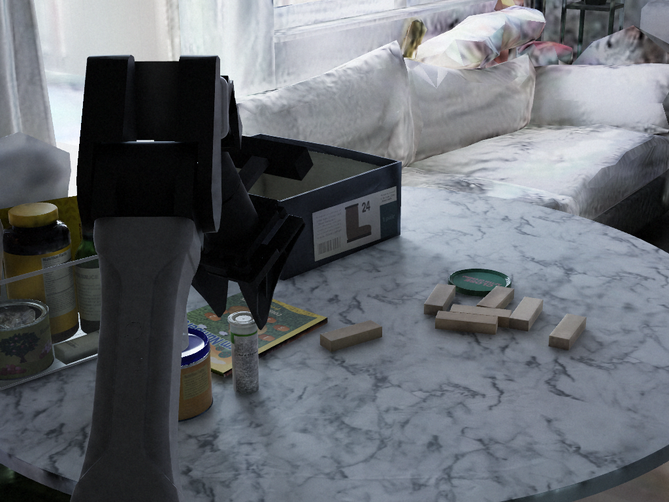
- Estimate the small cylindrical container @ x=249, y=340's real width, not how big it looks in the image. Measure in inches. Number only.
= 1.1
